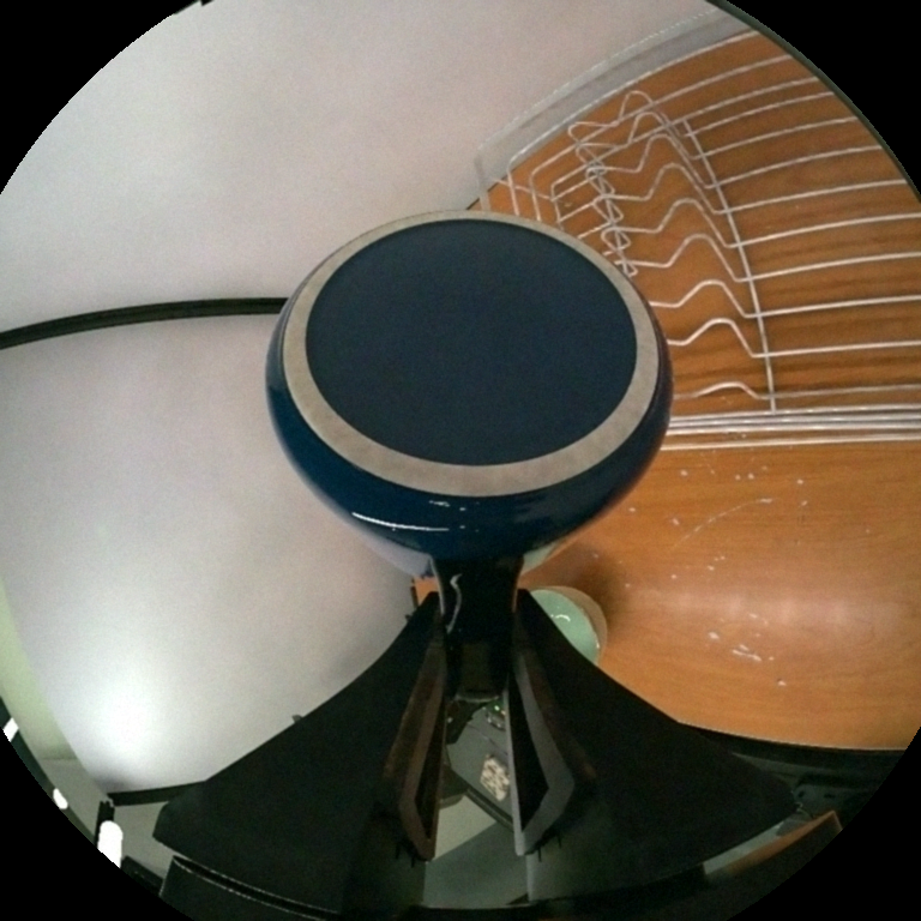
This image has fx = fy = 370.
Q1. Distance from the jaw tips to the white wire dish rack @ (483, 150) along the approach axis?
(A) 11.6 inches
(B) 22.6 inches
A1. A

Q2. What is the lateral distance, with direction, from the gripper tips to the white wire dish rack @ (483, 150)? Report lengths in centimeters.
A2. 1.6 centimeters right.

